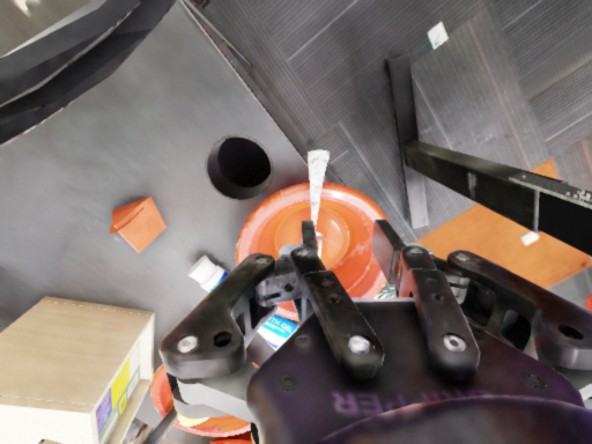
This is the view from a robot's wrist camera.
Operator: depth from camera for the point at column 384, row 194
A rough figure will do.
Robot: Approx. 1.11 m
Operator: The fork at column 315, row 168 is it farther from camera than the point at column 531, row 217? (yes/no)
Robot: No
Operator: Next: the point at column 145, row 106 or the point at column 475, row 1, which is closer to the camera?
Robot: The point at column 145, row 106
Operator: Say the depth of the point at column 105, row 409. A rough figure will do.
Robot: Approx. 0.33 m
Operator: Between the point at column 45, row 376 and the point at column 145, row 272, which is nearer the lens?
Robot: The point at column 45, row 376
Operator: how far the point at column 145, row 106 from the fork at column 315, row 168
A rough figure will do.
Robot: Approx. 0.19 m
